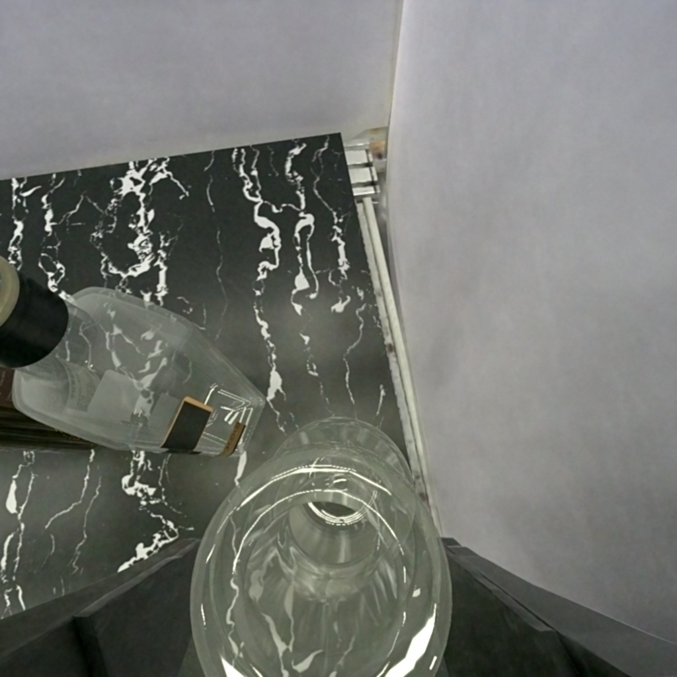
In the depth comparison of the clear glass bottle at (354,600) and the point at (530,313), the closer one is the clear glass bottle at (354,600).
Measured point to point, the clear glass bottle at (354,600) and the point at (599,282) are 8.0 cm apart.
The camera depth at the clear liquor bottle at (170,404) is 17.3 cm.
The distance between the lens and the point at (599,282) is 8.1 cm.
The z-distance from the camera to the point at (424,219) is 25.2 cm.
